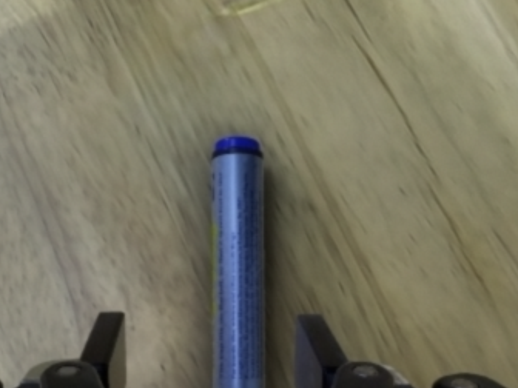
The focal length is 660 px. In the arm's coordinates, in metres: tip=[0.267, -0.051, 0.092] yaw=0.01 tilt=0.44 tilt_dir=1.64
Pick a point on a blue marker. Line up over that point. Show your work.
Blue marker: pixel (236, 162)
Where the gripper would land: (211, 349)
Offset right in the image ≈ 0.009 m
Offset up in the image ≈ 0.064 m
Image right, in the arm's axes = (cos(yaw), sin(yaw)) = (cos(0.01), sin(0.01)) = (1.000, 0.010)
Image up, in the arm's axes = (-sin(yaw), cos(yaw)) = (-0.010, 1.000)
Move = offset right * image right + offset up * image up = 0.009 * (1.000, 0.010) + 0.064 * (-0.010, 1.000) = (0.008, 0.064) m
Goal = tip + move = (0.267, -0.051) + (0.008, 0.064) = (0.275, 0.013) m
Distance to move = sqrt(0.008^2 + 0.064^2) = 0.064 m
Lined up already (within 0.02 m)? 0.064 >= 0.02, so no
